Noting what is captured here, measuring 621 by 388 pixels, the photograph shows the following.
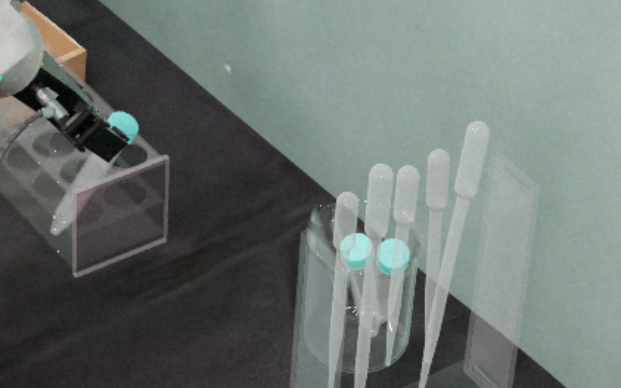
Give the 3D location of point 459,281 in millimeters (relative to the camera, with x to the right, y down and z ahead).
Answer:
(129, 76, 2467)

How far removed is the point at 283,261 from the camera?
1977 millimetres

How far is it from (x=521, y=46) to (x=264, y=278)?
40.1 centimetres

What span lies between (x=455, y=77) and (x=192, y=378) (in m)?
0.556

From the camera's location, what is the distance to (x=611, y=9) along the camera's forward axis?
2.154 metres

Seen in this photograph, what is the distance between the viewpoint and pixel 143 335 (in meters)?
1.911

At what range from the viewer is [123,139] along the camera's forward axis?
1.829 m

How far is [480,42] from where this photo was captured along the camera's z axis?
230.5cm

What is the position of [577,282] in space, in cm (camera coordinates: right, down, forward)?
(21.9, 7.3, 232.7)

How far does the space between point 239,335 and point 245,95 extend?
2.429 ft

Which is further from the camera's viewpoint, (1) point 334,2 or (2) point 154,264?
(1) point 334,2

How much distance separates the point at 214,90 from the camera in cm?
267.5

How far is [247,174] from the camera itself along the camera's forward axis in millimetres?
2047

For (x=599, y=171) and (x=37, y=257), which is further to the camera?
(x=599, y=171)

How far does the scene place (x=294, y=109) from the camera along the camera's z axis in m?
2.575

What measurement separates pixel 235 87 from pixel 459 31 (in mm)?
374

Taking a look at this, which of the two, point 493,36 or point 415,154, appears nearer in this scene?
point 493,36
